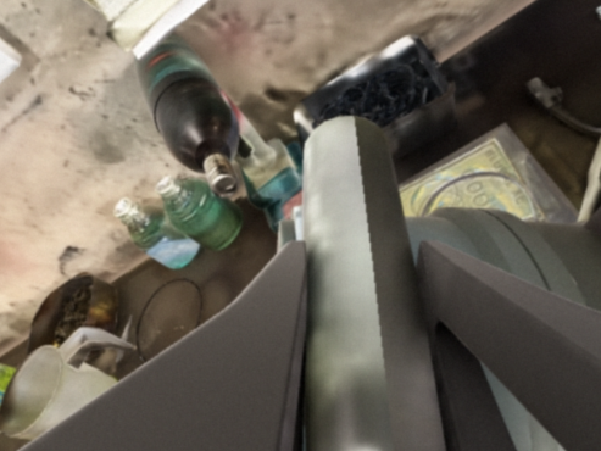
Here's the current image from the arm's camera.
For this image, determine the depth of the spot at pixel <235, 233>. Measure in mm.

550 millimetres.

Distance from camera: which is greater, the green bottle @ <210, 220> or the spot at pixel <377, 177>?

The green bottle @ <210, 220>.

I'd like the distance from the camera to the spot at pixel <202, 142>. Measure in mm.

313 millimetres.

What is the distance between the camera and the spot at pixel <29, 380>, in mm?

513 millimetres.

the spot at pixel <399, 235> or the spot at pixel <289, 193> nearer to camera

The spot at pixel <399, 235>.

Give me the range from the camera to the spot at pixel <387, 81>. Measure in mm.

498 millimetres.

